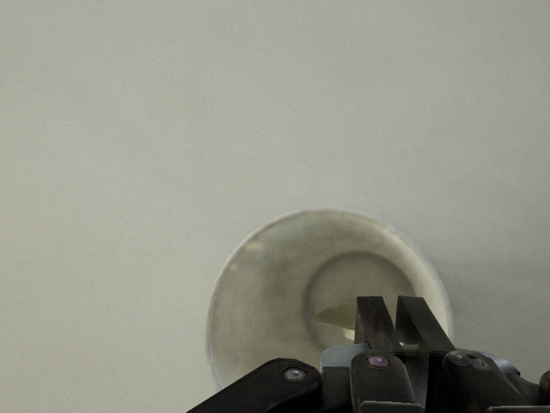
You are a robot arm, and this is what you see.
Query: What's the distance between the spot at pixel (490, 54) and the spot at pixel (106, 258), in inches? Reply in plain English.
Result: It's about 9.8 inches.
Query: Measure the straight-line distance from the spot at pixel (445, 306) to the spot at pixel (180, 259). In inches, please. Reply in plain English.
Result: Best guess: 7.3 inches.
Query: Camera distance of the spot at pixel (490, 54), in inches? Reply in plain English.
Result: It's 11.7 inches away.
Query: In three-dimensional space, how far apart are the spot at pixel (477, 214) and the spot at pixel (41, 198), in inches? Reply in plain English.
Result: Looks like 10.4 inches.
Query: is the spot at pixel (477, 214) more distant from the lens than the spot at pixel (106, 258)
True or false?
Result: False
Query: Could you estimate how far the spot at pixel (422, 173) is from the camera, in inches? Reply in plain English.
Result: The depth is 11.8 inches.
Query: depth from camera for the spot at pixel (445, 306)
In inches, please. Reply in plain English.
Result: Depth: 7.2 inches.
